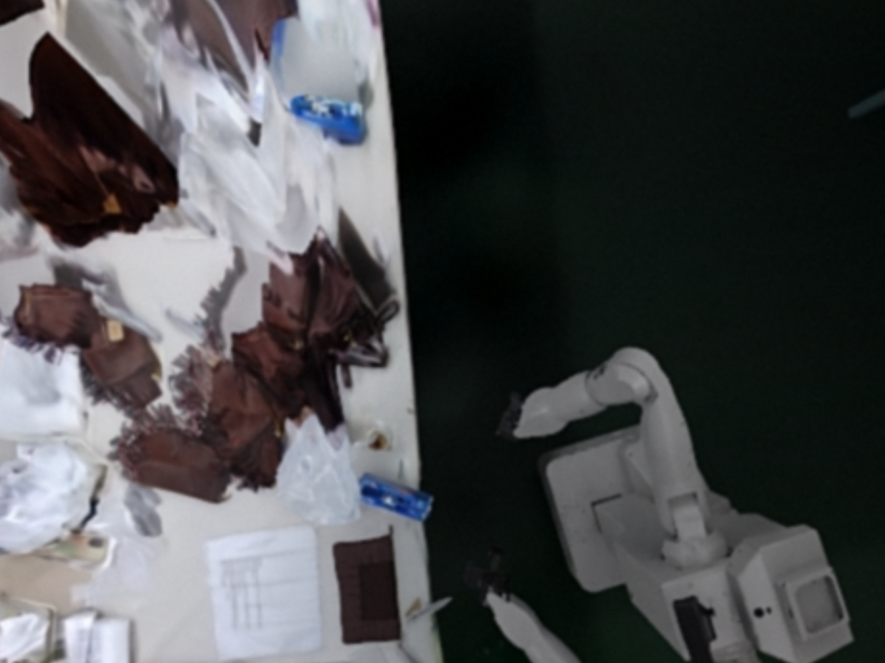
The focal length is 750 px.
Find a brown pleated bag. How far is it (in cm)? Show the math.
Position in the image: (354, 573)
Endpoints: (340, 617), (442, 605)
Apparent span = √((442 − 340)² + (617 − 605)²) = 103 px
Actual span ≈ 30.0 cm
Distance from the camera = focal length × actual span / apparent span = 750 × 30.0 / 103 = 218.4 cm
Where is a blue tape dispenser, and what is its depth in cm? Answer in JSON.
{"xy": [420, 506], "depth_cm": 219.2}
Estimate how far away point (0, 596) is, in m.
2.136
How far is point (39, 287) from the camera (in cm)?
228.6
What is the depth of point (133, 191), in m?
2.340
